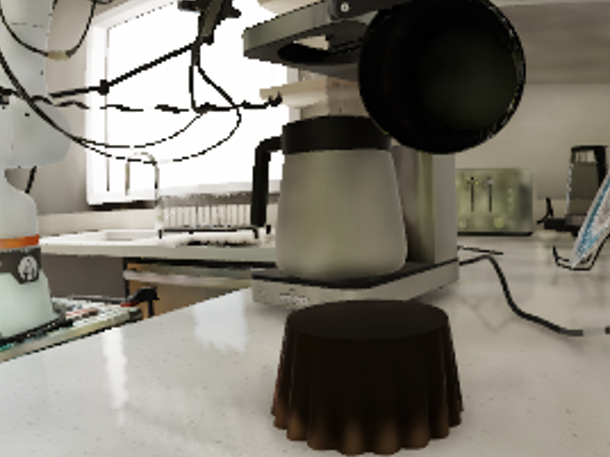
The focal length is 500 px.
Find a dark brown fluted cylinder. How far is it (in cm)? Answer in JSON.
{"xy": [410, 369], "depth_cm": 24.1}
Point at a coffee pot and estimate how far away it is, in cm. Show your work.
Pixel: (331, 208)
Edge pixels: (318, 118), (333, 279)
Span in pixels = sqrt((333 - 318)^2 + (279 - 118)^2) = 162 px
Actual span: about 17.2 cm
Depth = focal length * actual span / span in pixels = 500 * 17.2 / 162 = 53.1 cm
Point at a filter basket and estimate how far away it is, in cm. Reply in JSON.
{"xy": [476, 69], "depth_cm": 43.8}
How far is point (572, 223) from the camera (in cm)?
123.8
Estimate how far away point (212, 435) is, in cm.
26.4
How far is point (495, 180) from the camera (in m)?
1.322
